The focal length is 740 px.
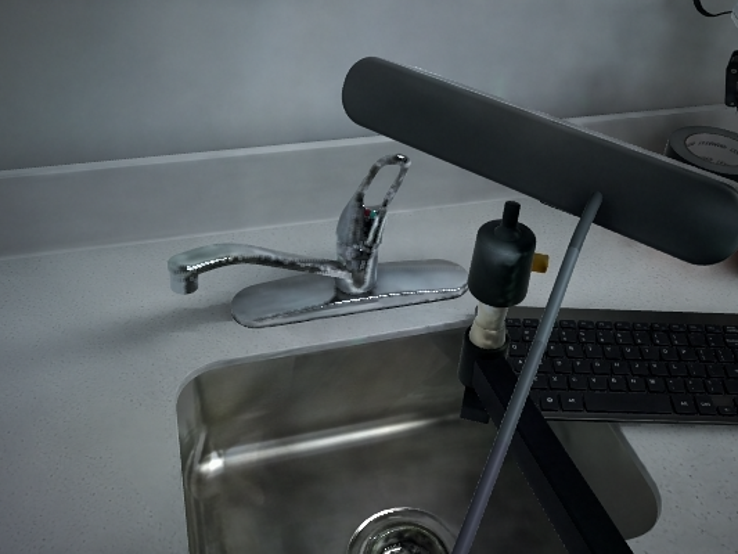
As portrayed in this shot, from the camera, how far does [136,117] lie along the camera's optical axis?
2.495 feet

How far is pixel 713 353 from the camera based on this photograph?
71.0 centimetres

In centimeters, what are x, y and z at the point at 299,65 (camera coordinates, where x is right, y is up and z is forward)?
(-7.2, 22.0, 77.0)

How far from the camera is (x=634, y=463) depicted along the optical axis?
0.638 meters

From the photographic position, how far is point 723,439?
64.9 centimetres

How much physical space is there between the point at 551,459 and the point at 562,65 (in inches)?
26.18

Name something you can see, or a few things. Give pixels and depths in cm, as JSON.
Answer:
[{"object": "faucet", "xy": [317, 297], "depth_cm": 74.9}]

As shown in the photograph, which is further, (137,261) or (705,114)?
(705,114)

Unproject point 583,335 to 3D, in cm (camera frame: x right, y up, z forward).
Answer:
(21.1, -5.8, 71.6)

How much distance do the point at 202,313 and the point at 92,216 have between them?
0.566ft

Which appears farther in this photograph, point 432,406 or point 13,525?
point 432,406

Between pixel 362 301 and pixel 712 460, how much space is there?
1.167ft

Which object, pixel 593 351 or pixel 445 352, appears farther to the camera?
pixel 445 352

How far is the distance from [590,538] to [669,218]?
116 mm

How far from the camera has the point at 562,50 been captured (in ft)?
2.753

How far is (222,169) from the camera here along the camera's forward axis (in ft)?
2.649

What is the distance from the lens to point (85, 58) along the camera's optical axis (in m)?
0.711

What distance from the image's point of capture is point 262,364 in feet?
2.411
